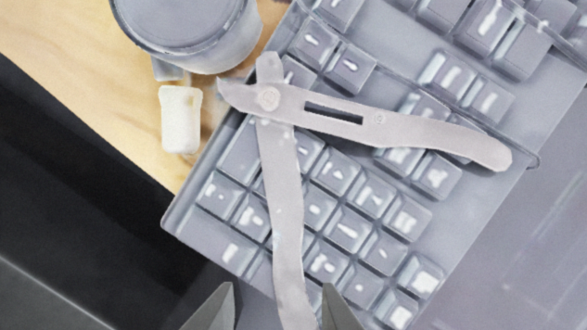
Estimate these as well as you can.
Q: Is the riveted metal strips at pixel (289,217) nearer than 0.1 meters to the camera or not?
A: no
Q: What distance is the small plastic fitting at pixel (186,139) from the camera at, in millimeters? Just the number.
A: 162
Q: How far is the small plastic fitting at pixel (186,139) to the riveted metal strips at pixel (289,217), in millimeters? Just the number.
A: 60
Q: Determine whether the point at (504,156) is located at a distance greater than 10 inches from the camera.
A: no
